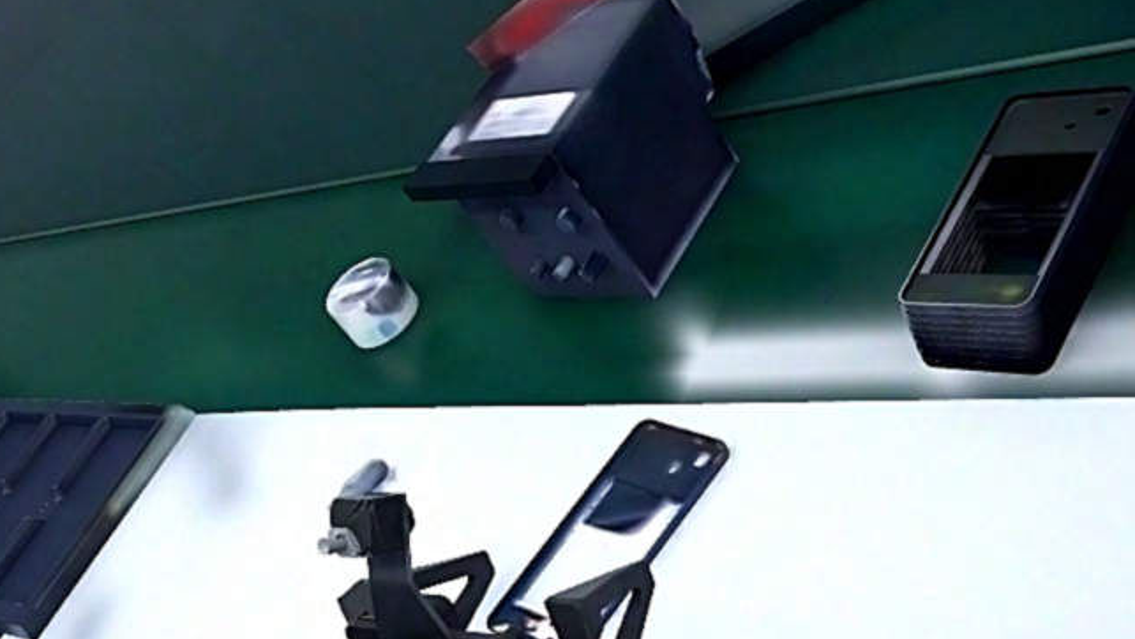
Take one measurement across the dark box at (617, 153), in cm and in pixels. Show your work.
Real size ≈ 18.1 cm
Edges: (490, 76), (709, 209)
Apparent size = √((709 − 490)² + (209 − 76)²) = 256 px
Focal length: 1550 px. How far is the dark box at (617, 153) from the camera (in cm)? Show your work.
Depth = focal length × real size / apparent size = 1550 × 18.1 / 256 = 109.6 cm
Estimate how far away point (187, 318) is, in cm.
146.1
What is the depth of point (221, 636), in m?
1.07
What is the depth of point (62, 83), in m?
2.22
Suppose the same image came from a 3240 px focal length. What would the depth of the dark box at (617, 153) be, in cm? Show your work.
Depth = focal length × real size / apparent size = 3240 × 18.1 / 256 = 229.1 cm
